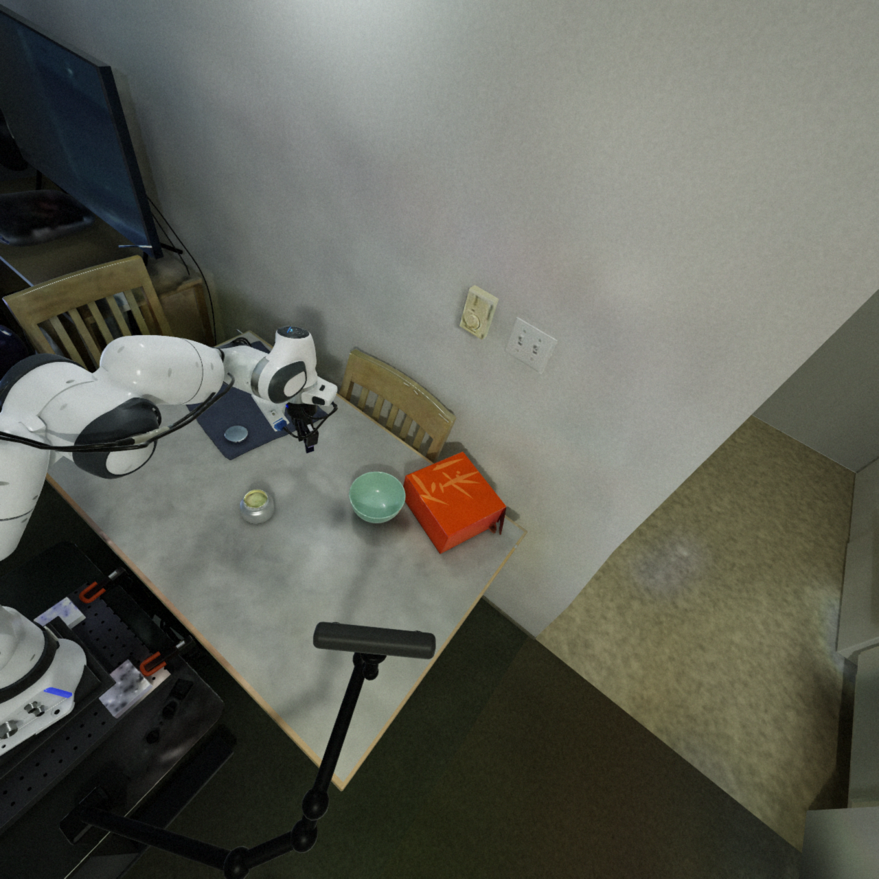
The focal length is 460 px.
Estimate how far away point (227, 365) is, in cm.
97.6
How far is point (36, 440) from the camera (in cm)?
58.8
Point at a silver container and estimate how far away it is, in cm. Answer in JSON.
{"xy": [257, 503], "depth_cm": 118.6}
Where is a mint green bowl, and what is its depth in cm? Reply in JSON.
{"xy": [379, 499], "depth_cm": 131.0}
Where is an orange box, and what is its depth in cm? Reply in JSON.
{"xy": [470, 509], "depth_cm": 123.0}
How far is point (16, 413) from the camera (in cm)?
60.0
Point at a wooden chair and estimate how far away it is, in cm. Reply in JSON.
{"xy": [71, 294], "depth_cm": 148.6}
